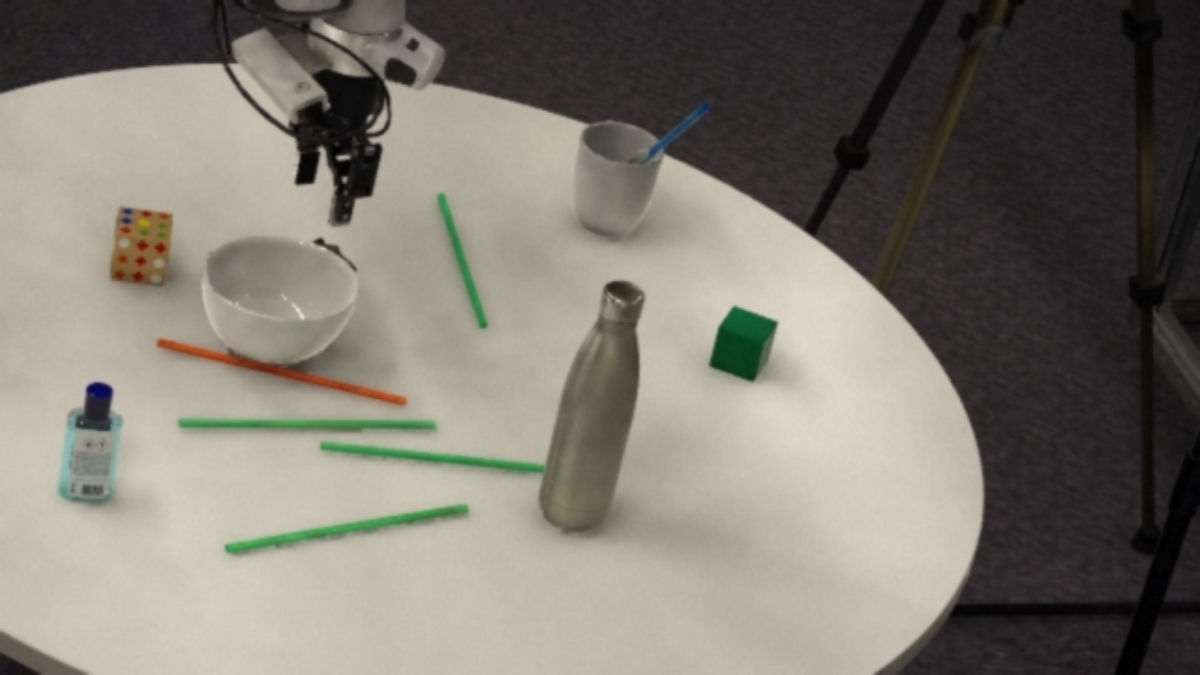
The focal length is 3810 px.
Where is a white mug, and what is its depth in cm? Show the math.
Position in the image: (615, 210)
Opposite edges: (601, 234), (626, 123)
Size in pixels = √((626 - 601)² + (234 - 123)²) = 114 px
True size ≈ 12.3 cm
Depth = focal length × true size / size in pixels = 3810 × 12.3 / 114 = 411.1 cm
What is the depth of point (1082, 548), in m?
5.063
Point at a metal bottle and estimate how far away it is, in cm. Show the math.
Position in the image: (574, 507)
Opposite edges: (557, 414), (629, 432)
Size in pixels = √((629 - 557)² + (432 - 414)²) = 74 px
True size ≈ 6.9 cm
Depth = focal length × true size / size in pixels = 3810 × 6.9 / 74 = 355.3 cm
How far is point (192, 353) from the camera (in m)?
3.689
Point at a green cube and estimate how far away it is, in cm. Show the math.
Position in the image: (745, 344)
Opposite edges: (733, 374), (753, 313)
Size in pixels = √((753 - 733)² + (374 - 313)²) = 64 px
True size ≈ 6.7 cm
Depth = focal length × true size / size in pixels = 3810 × 6.7 / 64 = 398.9 cm
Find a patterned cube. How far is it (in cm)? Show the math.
Position in the image: (143, 265)
Opposite edges: (136, 282), (145, 210)
Size in pixels = √((145 - 136)² + (282 - 210)²) = 73 px
True size ≈ 7.3 cm
Depth = focal length × true size / size in pixels = 3810 × 7.3 / 73 = 381.0 cm
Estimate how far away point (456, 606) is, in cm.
343.1
